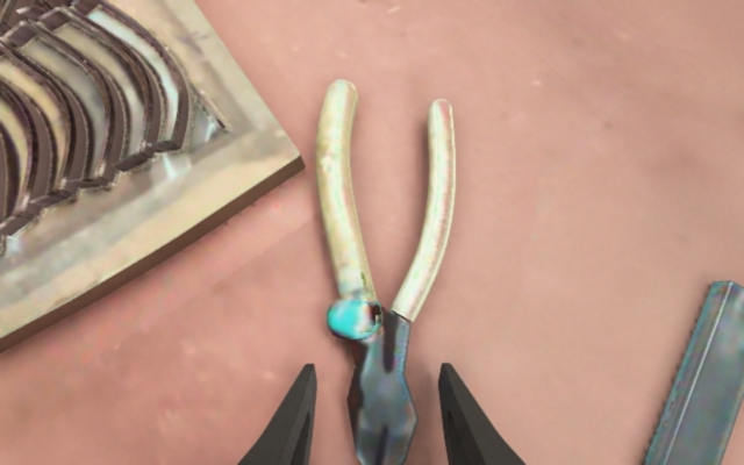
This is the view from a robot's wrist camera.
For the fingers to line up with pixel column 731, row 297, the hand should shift 14.8 centimetres right.
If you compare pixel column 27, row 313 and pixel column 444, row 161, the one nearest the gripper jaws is pixel column 444, row 161.
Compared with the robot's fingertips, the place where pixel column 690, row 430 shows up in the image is lower.
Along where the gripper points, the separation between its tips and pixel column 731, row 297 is 2.4 centimetres.
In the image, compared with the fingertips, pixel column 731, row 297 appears higher.
